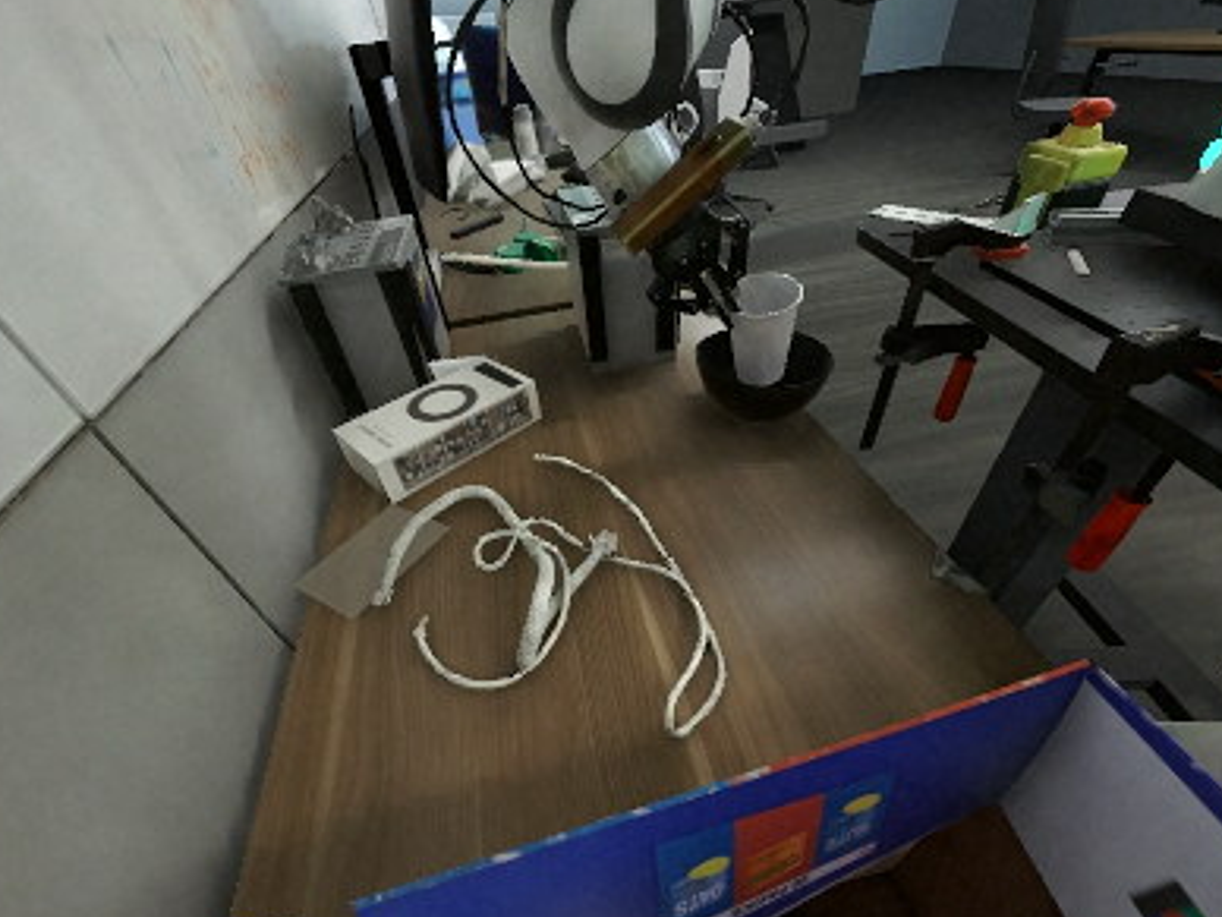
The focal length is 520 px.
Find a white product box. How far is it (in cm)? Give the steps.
Pixel: (458, 426)
Edges: (353, 468), (517, 372)
Span in the image = sqrt((517 - 353)^2 + (468 - 372)^2) = 190 px
True span: about 24.0 cm
Distance from the camera = focal length * true span / span in the image = 520 * 24.0 / 190 = 65.7 cm
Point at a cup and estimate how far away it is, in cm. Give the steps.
Pixel: (766, 329)
Edges: (731, 329), (793, 329)
Span in the image = 793 - 731 = 62 px
True span: about 7.1 cm
Distance from the camera = focal length * true span / span in the image = 520 * 7.1 / 62 = 59.5 cm
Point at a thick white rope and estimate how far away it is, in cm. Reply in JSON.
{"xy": [401, 540], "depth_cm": 54.6}
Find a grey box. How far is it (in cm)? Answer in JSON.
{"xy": [360, 278], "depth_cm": 62.1}
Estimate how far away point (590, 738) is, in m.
0.39
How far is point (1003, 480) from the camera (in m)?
0.58
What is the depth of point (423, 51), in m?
0.75
